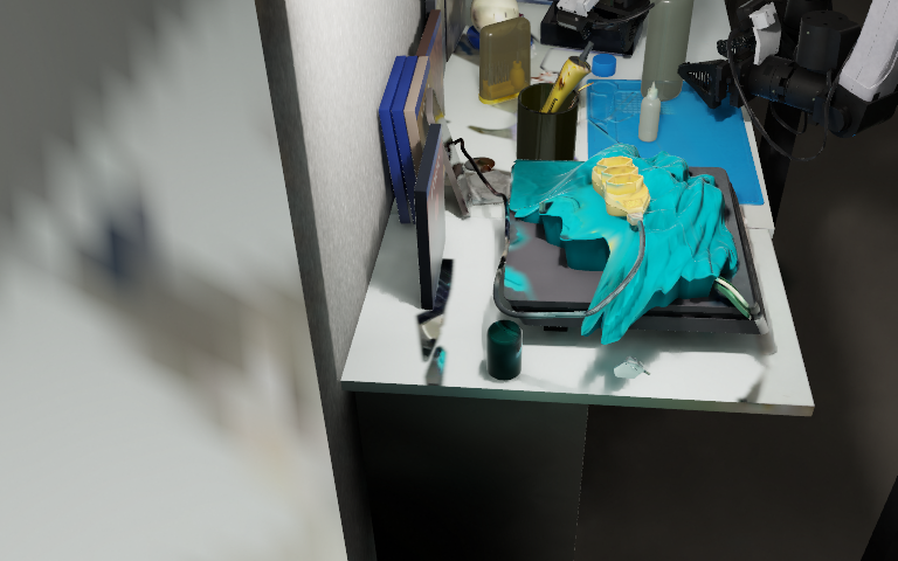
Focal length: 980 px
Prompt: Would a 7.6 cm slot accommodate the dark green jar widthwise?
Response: yes

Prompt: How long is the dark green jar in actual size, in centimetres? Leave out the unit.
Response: 6.6

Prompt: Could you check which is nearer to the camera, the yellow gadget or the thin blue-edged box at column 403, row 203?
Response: yellow gadget

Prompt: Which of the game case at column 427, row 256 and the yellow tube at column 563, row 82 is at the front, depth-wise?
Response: game case

